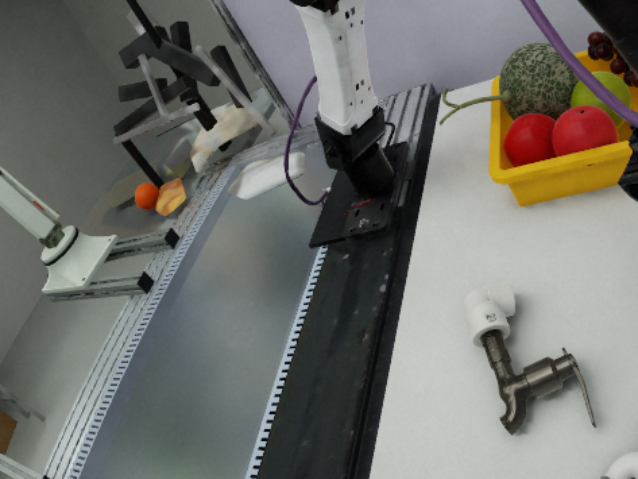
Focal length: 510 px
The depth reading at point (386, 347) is 0.55 m.
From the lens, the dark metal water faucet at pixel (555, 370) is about 0.38 m away.
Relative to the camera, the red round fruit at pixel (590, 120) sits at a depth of 0.48 m.
